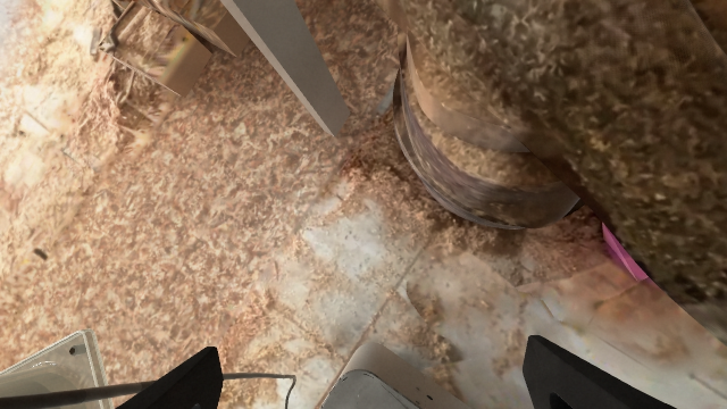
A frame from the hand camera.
The distance between the camera and point (414, 115) comes out to 478 mm.
The distance between the camera and point (586, 139) comes out to 321 mm.
Between point (549, 49) and point (468, 155), the one lying at greater depth is point (468, 155).
